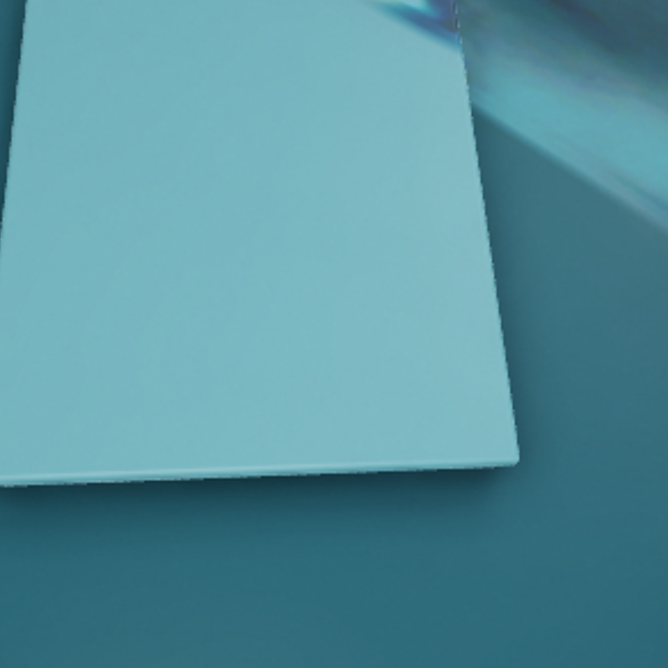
Input: From where this photo was taken, how far away is the laptop at 168,275 (cm)?
Output: Approximately 48.9 cm.
Input: How far back from the lens is the point at 133,168 (cm)?
Output: It's about 51.4 cm away.
Input: Need the closer of the point at 328,124 and the point at 3,438 to the camera.
Output: It's the point at 3,438.
